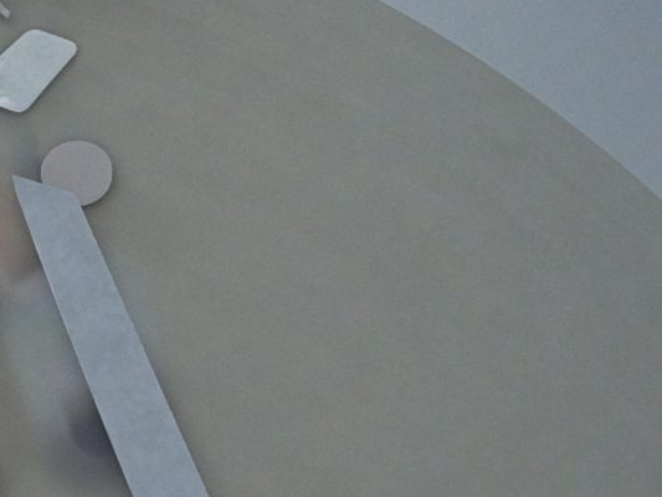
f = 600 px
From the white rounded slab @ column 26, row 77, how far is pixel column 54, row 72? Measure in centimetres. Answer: 3.1
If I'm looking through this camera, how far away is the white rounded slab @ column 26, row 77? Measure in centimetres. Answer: 58.7
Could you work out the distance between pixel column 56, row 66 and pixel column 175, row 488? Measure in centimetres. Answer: 47.1
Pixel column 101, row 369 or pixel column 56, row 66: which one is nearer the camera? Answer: pixel column 101, row 369
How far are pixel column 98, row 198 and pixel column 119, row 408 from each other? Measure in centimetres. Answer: 22.1
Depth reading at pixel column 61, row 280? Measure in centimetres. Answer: 47.4
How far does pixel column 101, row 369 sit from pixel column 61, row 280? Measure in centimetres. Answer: 8.7
